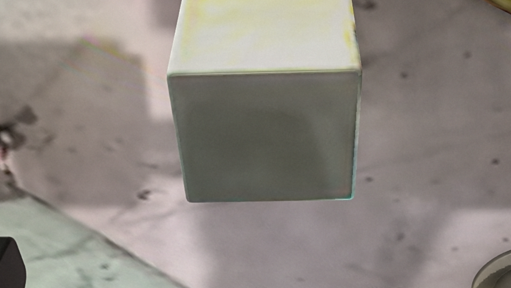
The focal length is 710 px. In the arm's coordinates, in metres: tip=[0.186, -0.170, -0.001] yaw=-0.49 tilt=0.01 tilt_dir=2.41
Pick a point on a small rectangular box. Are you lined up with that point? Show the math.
Small rectangular box: pixel (281, 64)
Spot straight below the gripper: (270, 154)
Offset right in the image ≈ 0.002 m
Offset up in the image ≈ 0.020 m
Image right, in the arm's axes = (cos(yaw), sin(yaw)) = (cos(-0.49), sin(-0.49)) = (0.882, -0.471)
Image up, in the arm's axes = (-sin(yaw), cos(yaw)) = (0.471, 0.882)
Move = offset right × image right + offset up × image up = 0.002 × (0.882, -0.471) + 0.020 × (0.471, 0.882) = (0.011, 0.017) m
Goal = tip + move = (0.186, -0.170) + (0.011, 0.017) = (0.197, -0.153) m
Distance to move = √(0.011² + 0.017²) = 0.02025 m
Lined up (within 0.02 m)? 0.02025 ≥ 0.02, so no
